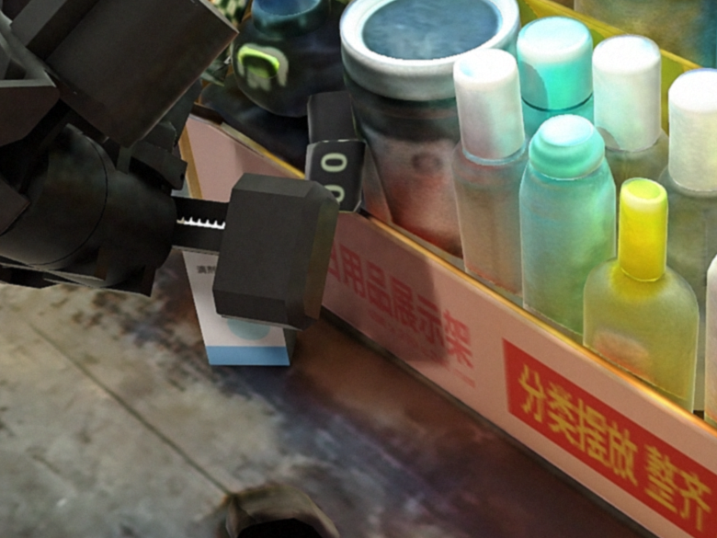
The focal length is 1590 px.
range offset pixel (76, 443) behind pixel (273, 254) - 152 millimetres
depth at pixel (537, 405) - 745 millimetres
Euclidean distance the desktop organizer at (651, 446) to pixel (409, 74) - 199 millimetres
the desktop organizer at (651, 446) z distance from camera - 688 millimetres
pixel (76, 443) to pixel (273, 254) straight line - 210 millimetres
